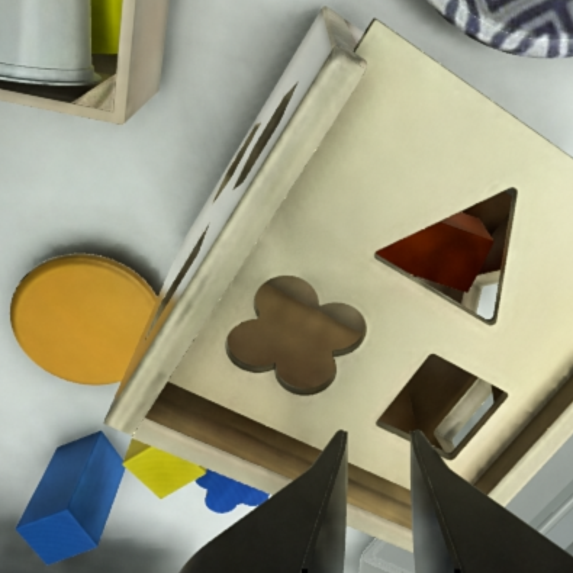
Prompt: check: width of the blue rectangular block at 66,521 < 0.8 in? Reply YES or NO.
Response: NO

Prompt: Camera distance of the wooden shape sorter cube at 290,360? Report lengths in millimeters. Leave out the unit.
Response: 288

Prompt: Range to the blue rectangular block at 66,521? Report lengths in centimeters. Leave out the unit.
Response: 32.7

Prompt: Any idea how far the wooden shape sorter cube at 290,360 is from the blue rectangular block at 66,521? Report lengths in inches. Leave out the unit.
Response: 6.0

